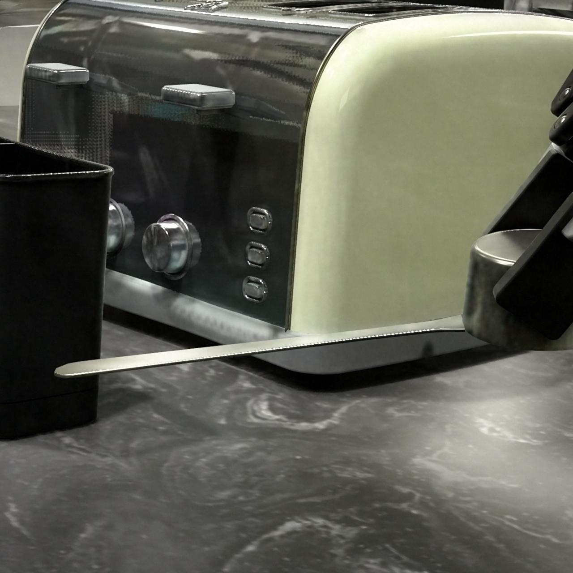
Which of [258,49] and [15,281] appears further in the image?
[258,49]

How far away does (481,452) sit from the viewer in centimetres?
61.0

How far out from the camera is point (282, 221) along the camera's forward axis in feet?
2.220

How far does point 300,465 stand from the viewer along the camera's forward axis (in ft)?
1.923

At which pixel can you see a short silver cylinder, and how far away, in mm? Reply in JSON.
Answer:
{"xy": [488, 269], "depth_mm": 403}

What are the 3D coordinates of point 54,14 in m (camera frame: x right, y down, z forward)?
(-0.134, -0.157, 0.830)

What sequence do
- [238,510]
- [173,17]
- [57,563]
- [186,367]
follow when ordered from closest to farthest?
1. [57,563]
2. [238,510]
3. [186,367]
4. [173,17]

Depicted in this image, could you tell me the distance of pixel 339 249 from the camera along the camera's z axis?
0.668 m

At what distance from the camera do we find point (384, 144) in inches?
26.53

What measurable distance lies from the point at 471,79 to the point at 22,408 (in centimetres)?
27.5

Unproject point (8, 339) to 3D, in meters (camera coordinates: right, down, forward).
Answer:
(-0.114, 0.022, 0.590)

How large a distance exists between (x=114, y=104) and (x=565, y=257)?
0.425 metres

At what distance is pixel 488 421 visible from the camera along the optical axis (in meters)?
0.651

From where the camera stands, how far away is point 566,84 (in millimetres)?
446

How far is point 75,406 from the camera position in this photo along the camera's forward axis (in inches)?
24.27

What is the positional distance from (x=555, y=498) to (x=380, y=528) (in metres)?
0.080

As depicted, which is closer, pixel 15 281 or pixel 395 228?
pixel 15 281

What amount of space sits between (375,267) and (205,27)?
0.158 metres
